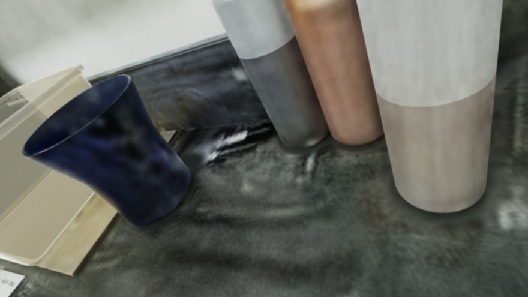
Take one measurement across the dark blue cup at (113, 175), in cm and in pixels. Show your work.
True span ≈ 13.2 cm
Edges: (68, 102), (145, 225)
Apparent span = √((145 − 68)² + (225 − 102)²) = 145 px
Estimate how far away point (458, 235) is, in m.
0.157
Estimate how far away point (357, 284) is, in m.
0.160
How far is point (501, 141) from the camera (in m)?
0.186
